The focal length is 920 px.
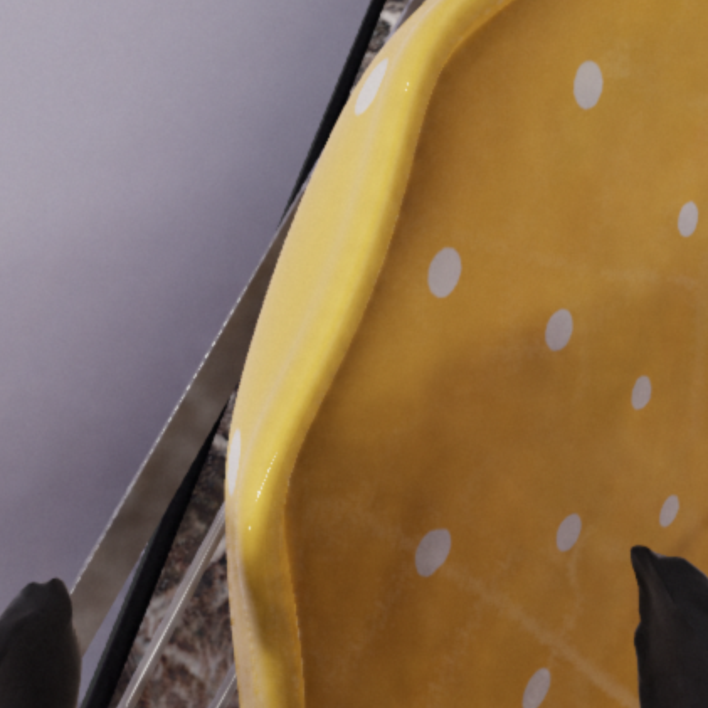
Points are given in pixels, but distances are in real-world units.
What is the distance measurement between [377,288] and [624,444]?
6.8 cm

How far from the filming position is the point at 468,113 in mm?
118

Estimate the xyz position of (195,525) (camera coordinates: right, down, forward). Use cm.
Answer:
(-5.8, 6.0, 35.6)

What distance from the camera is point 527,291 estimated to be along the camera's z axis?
136 millimetres

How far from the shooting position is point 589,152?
0.450 ft

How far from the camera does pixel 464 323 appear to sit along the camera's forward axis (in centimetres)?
13.0

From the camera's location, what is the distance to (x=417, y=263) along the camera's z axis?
12.0cm

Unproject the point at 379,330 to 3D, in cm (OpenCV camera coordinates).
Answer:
(0.3, -0.4, 11.9)

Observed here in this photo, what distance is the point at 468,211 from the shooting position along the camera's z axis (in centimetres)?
12.4

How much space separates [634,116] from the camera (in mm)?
142

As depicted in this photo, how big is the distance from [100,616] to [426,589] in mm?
114

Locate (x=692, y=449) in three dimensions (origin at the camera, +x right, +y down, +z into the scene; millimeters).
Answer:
(63, 16, 180)

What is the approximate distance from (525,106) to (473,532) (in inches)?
2.46

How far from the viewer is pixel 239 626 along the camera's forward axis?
11.3cm

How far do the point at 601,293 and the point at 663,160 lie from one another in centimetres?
2.5

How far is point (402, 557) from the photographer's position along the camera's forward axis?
13.4 centimetres

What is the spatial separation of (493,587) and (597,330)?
0.139 ft

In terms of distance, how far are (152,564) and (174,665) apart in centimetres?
8.0
